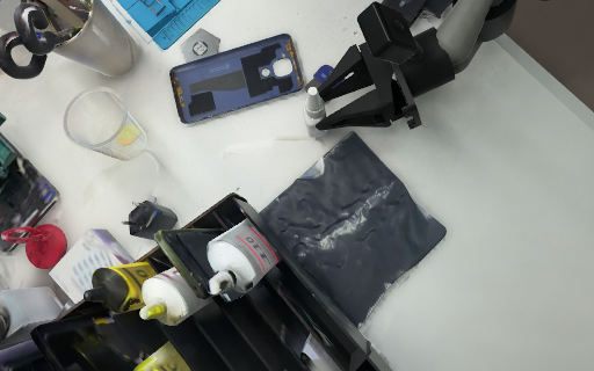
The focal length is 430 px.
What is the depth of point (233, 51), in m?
0.541
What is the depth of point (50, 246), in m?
0.533
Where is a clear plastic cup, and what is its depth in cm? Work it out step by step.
Location: (101, 111)
Opposite edges: (98, 151), (116, 91)
Apparent size = √((116 − 98)² + (151 − 91)²) = 63 px
Actual size ≈ 6.8 cm
Distance from the camera = focal length × actual size ÷ apparent size = 430 × 6.8 ÷ 63 = 46.4 cm
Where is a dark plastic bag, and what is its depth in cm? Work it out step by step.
Location: (366, 233)
Opposite edges: (303, 173), (400, 276)
Apparent size = √((400 − 303)² + (276 − 173)²) = 141 px
Actual size ≈ 16.0 cm
Distance from the camera = focal length × actual size ÷ apparent size = 430 × 16.0 ÷ 141 = 48.8 cm
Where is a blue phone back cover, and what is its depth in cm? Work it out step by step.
Location: (241, 84)
Opposite edges: (174, 97), (297, 60)
Apparent size = √((297 − 174)² + (97 − 60)²) = 128 px
Actual size ≈ 16.2 cm
Distance from the camera = focal length × actual size ÷ apparent size = 430 × 16.2 ÷ 128 = 54.4 cm
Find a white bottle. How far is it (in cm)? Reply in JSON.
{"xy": [312, 132], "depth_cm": 48.5}
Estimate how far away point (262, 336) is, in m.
0.422
